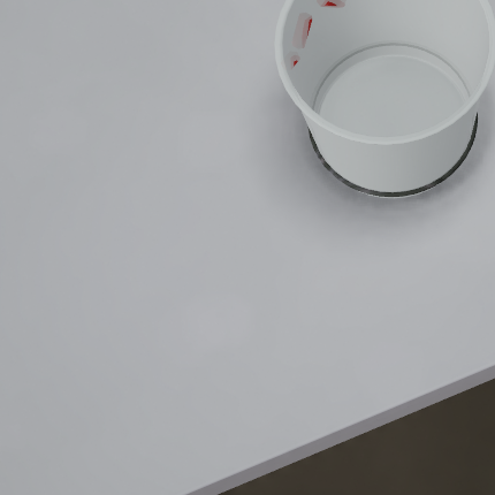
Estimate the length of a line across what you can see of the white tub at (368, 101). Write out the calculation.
Real size ≈ 11.4 cm
Edge pixels: (300, 109), (494, 18)
Apparent size = √((494 - 300)² + (109 - 18)²) = 214 px
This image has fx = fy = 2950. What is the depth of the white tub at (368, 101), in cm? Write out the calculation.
Distance from the camera = focal length × real size / apparent size = 2950 × 11.4 / 214 = 157.1 cm
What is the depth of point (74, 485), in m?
1.58
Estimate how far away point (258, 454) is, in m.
1.58
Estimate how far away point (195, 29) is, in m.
1.68
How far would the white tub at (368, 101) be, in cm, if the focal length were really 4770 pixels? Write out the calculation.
Distance from the camera = focal length × real size / apparent size = 4770 × 11.4 / 214 = 254.1 cm
